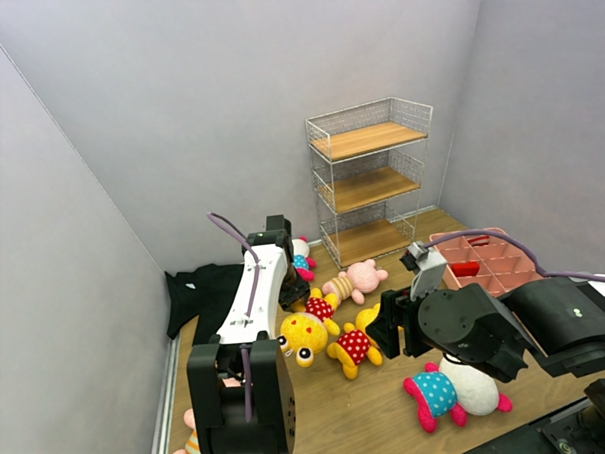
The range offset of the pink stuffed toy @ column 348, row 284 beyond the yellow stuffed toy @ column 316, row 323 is 0.22m.
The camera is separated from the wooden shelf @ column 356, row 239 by 1.02m.
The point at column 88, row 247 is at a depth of 0.60m.
